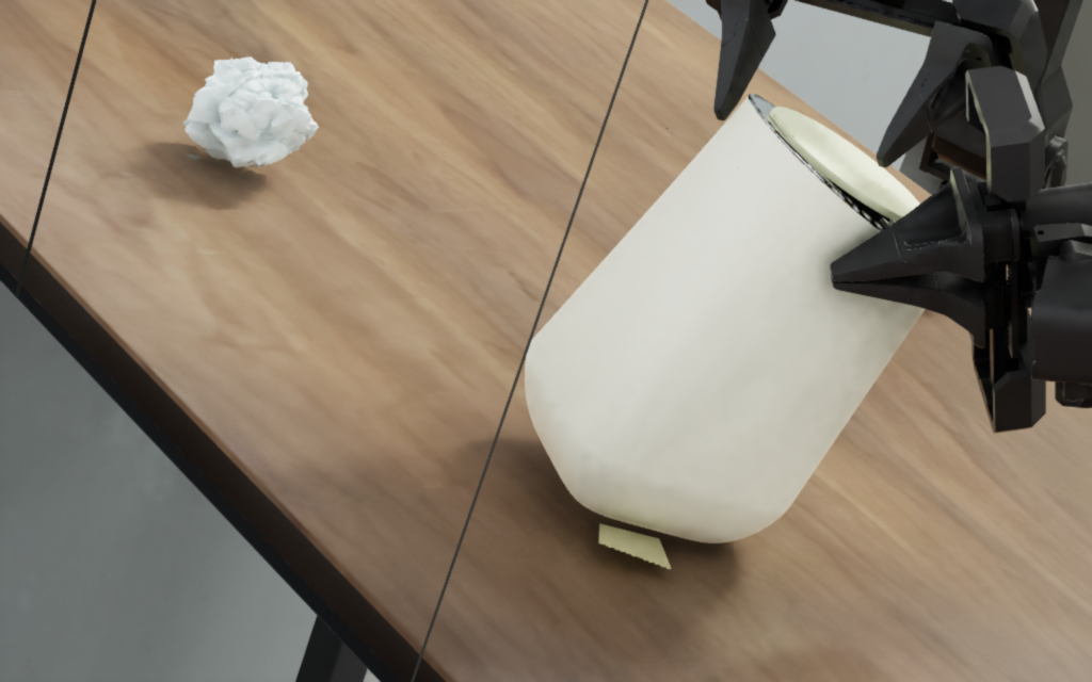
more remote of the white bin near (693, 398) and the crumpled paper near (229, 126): The crumpled paper.
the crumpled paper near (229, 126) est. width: 0.07 meters.
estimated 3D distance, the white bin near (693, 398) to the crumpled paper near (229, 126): 0.40 meters.
